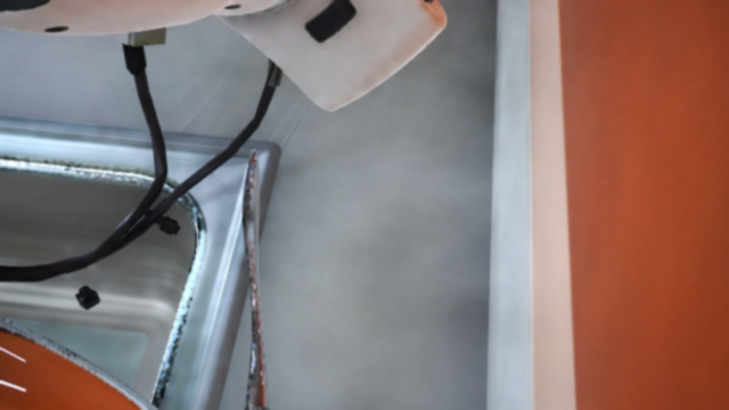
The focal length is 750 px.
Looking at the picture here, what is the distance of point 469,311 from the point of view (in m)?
0.375

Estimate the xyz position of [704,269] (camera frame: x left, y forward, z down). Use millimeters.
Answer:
(-67, 148, 13)

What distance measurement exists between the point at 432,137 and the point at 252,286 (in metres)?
0.178

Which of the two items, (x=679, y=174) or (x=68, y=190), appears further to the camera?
(x=68, y=190)

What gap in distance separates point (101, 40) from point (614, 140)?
369 millimetres

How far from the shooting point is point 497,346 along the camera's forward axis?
0.331m

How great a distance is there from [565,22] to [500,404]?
16.8 cm

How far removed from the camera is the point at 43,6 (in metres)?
0.180

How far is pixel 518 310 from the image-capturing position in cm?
28.2

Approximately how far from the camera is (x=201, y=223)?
402 mm

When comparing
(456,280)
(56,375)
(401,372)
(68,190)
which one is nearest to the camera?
(56,375)

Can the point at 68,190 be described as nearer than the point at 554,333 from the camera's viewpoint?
No

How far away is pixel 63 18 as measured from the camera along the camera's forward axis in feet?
0.617

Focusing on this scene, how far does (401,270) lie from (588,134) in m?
0.150

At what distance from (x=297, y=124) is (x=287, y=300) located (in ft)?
0.385

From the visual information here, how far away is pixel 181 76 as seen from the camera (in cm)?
46.8

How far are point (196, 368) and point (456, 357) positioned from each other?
0.124 metres

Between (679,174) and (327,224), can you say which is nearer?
(679,174)

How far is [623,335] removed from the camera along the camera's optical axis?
19.7 cm

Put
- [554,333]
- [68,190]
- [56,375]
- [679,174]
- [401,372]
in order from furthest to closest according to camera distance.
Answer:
1. [68,190]
2. [401,372]
3. [554,333]
4. [679,174]
5. [56,375]

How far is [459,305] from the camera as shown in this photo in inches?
14.83

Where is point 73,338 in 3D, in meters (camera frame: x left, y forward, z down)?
(0.188, 0.484, 0.086)

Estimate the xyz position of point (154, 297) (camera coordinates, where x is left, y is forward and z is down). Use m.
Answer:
(0.138, 0.492, 0.061)
